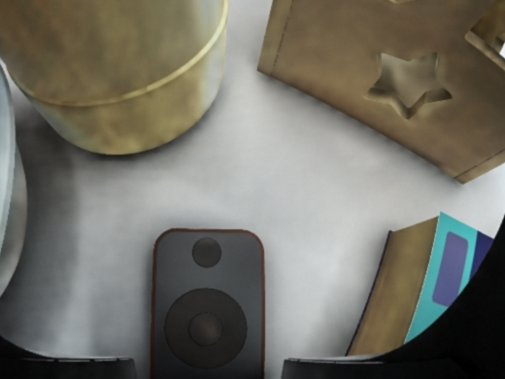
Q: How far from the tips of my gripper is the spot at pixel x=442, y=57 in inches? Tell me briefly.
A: The fingertips are 5.8 in from the spot at pixel x=442, y=57.
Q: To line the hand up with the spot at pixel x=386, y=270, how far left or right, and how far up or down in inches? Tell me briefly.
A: Roughly 3.1 in right and 1.0 in up.
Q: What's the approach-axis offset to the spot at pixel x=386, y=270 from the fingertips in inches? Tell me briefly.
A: Something like 0.9 in.
